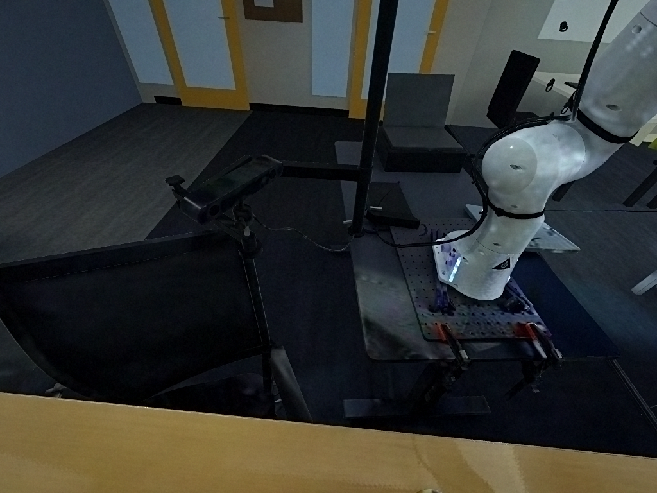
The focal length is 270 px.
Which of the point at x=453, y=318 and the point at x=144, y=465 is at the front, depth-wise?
Should be the point at x=144, y=465.
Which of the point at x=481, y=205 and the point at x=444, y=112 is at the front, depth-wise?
Should be the point at x=481, y=205.
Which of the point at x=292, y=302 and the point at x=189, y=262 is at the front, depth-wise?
Should be the point at x=189, y=262.
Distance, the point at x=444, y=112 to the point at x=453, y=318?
Around 109 cm, point to point.
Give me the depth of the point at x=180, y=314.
I'd say 60 cm.
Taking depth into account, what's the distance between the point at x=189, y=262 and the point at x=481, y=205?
About 102 cm apart.
